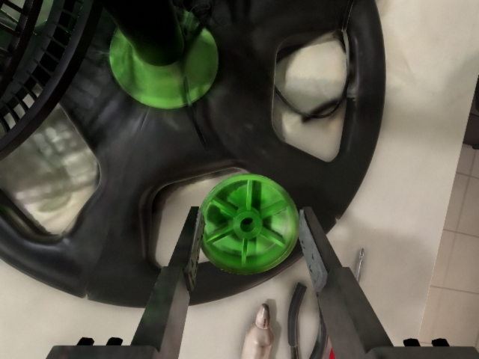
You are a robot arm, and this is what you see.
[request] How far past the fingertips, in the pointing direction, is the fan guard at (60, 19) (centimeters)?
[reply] The fan guard at (60, 19) is 12.5 cm ahead.
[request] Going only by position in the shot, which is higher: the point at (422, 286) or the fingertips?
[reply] In the shot, the fingertips appear higher than the point at (422, 286).
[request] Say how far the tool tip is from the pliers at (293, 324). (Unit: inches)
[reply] I'd put it at 8.3 in.
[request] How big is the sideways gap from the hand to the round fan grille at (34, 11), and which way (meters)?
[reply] For the round fan grille at (34, 11): 0.117 m to the left.
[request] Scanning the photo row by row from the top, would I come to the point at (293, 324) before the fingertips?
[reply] No.
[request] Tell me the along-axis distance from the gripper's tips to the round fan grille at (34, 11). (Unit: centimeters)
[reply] It's 5.7 cm.
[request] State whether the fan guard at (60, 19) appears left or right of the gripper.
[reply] Easy: left.
